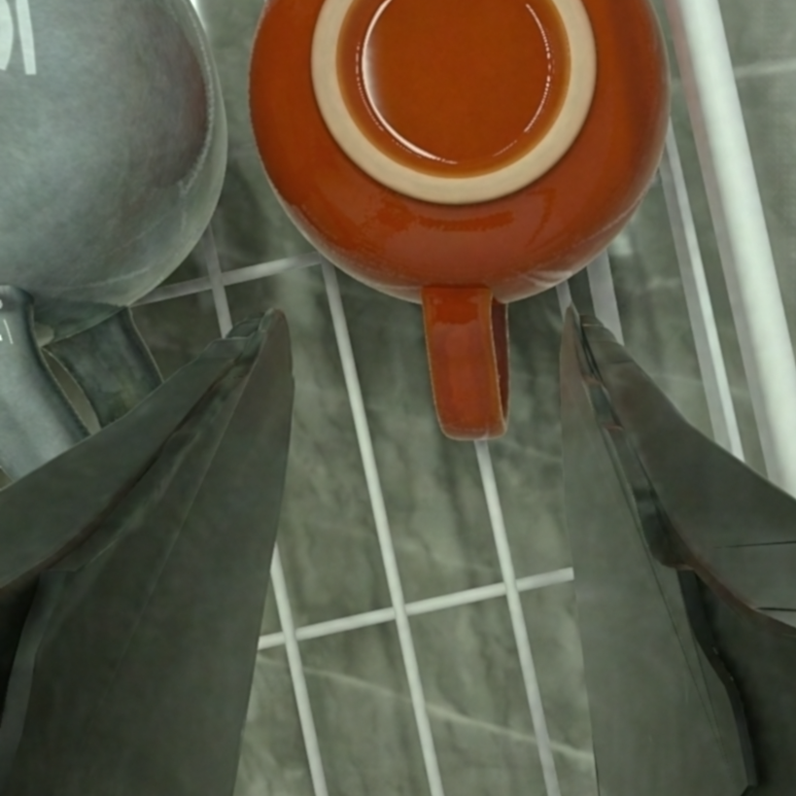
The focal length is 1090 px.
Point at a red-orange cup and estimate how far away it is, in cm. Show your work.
Position in the image: (426, 70)
Opposite edges: (316, 248), (653, 6)
Size in pixels = √((653 − 316)² + (248 − 6)²) = 415 px
Physical size ≈ 7.7 cm
Depth = focal length × physical size / size in pixels = 1090 × 7.7 / 415 = 20.2 cm
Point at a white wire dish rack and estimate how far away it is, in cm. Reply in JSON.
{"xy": [788, 438], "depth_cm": 15.0}
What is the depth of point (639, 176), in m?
0.20
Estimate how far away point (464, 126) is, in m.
0.19
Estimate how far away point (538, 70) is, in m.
0.19
